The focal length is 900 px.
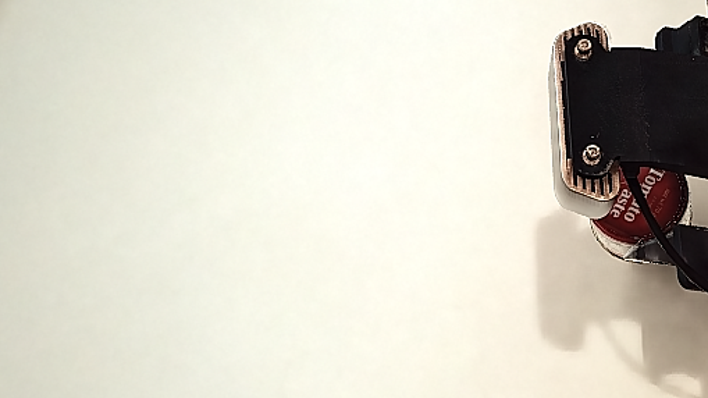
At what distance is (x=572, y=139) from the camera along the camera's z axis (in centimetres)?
33.7

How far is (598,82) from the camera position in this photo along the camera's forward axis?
34.4 cm

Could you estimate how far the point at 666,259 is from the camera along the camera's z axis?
40.1 centimetres

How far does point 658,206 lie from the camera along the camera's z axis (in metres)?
0.432

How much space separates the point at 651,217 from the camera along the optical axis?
35.0cm

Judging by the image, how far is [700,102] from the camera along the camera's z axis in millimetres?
345

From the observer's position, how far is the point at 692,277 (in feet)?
1.148

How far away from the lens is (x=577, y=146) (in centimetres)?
33.6

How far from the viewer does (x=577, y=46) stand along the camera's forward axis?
13.59 inches
